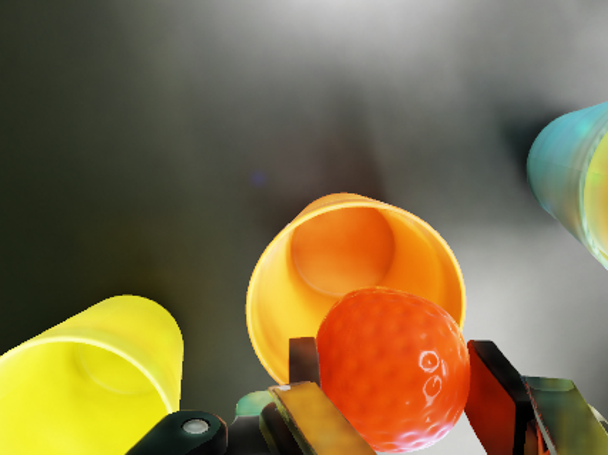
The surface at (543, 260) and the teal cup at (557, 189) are 7.3 centimeters apart.
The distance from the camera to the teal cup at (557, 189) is 24.4 centimeters.
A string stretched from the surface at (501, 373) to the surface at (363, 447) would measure 6.3 centimeters.
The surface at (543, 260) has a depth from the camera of 30.7 centimeters.
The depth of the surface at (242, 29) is 28.1 centimeters.
